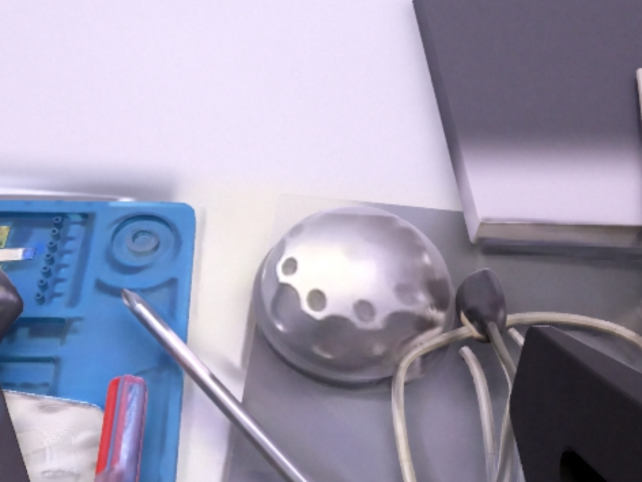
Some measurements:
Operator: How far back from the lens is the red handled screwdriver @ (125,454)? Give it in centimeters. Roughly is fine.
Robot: Estimated at 25 cm.
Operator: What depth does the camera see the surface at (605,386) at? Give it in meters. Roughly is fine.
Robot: 0.07 m or so.
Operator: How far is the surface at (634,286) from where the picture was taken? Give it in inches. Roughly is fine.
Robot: I'd estimate 13 in.
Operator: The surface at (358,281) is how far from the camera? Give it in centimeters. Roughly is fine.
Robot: I'd say 28 cm.
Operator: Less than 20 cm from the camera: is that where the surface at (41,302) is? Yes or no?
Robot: No
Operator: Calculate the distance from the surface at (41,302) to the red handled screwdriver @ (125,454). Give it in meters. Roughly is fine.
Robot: They're about 0.09 m apart.
